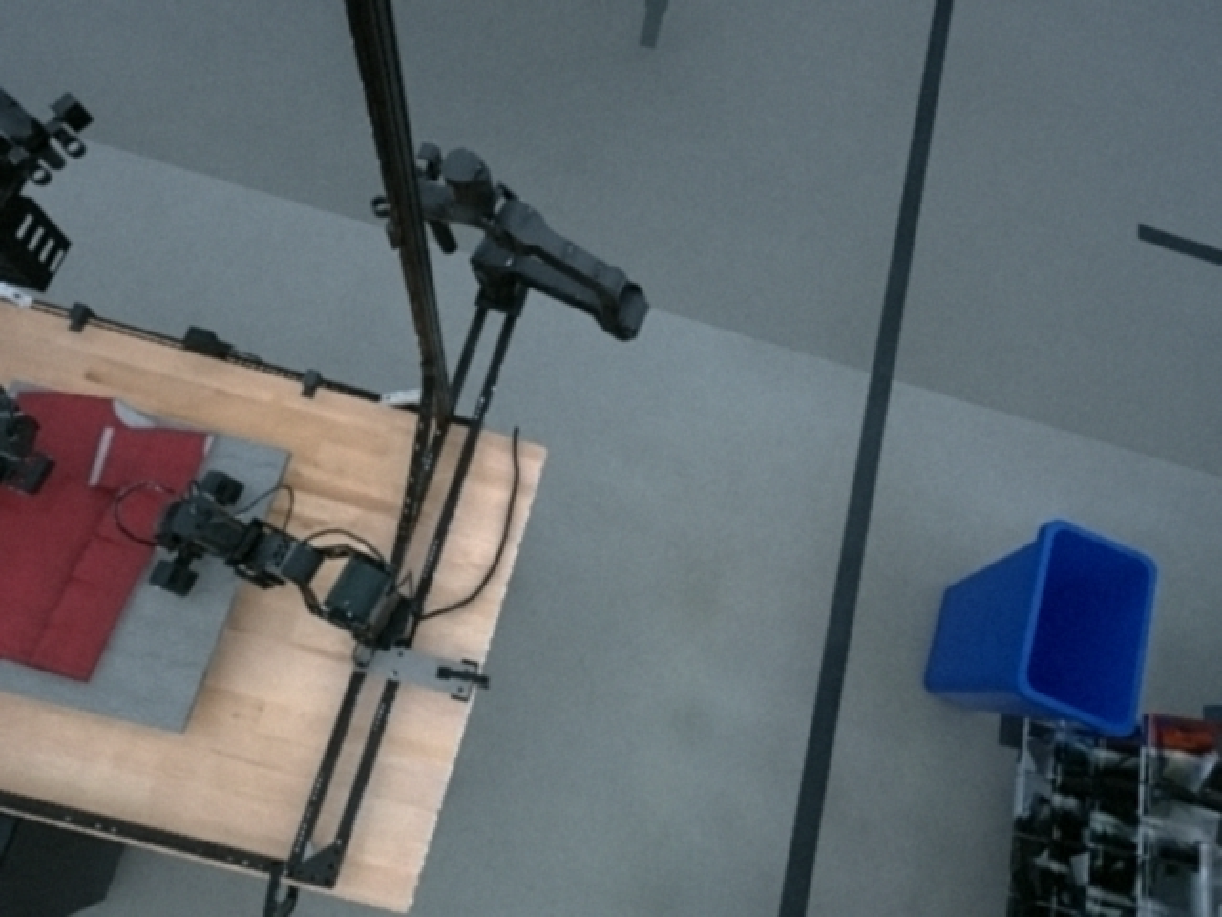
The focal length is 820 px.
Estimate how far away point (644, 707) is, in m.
2.157
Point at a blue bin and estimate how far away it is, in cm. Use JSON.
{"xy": [1022, 637], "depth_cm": 181.5}
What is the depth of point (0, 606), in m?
1.195
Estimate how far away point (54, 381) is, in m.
1.389
